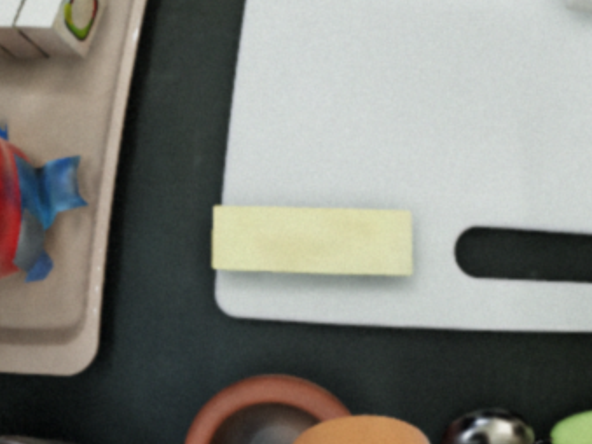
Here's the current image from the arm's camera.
Looking at this picture, how long is the yellow block at x=234, y=226, in millimeters?
Answer:
76 millimetres.
How wide is the yellow block at x=234, y=226 from the gripper's point of view, in millimeters?
Answer:
25 millimetres.
